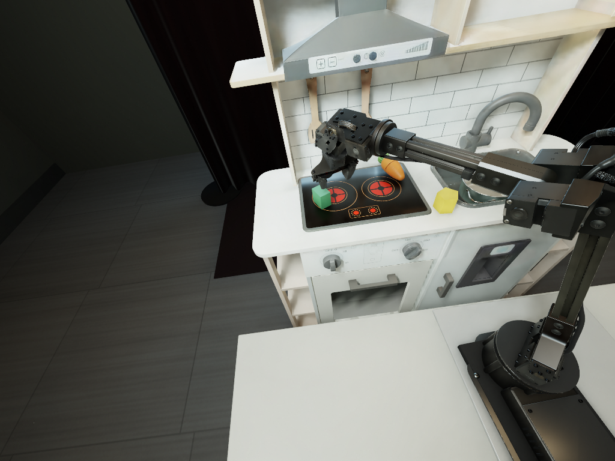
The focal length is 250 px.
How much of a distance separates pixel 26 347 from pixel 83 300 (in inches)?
9.55

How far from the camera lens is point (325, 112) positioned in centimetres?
58.9

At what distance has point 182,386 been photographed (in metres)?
0.888

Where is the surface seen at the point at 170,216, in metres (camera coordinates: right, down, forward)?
(-0.812, -0.080, 1.500)

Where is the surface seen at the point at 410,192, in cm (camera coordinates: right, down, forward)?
(23.7, -8.8, 58.3)

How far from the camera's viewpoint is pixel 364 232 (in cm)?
52.6

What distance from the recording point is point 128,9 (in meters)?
1.341

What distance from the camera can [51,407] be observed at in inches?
35.21

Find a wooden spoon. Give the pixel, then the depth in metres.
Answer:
(365, 86), 0.533 metres

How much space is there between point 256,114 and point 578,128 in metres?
1.745

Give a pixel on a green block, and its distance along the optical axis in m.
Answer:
[324, 195], 0.556 m

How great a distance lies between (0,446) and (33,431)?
0.320ft

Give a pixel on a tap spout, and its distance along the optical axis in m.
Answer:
[537, 108], 0.551 m

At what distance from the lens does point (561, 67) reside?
52.8 centimetres

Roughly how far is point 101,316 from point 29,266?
67.9cm

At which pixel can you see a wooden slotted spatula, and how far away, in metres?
(314, 111), 0.561 metres

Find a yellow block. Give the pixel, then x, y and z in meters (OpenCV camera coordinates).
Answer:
(447, 205), at (0.284, -0.051, 0.515)

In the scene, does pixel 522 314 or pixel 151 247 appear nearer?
pixel 522 314

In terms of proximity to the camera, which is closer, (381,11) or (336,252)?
(381,11)

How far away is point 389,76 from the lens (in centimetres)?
54.4

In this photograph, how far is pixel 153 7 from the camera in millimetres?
961

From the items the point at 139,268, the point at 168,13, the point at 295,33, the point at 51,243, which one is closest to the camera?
the point at 295,33
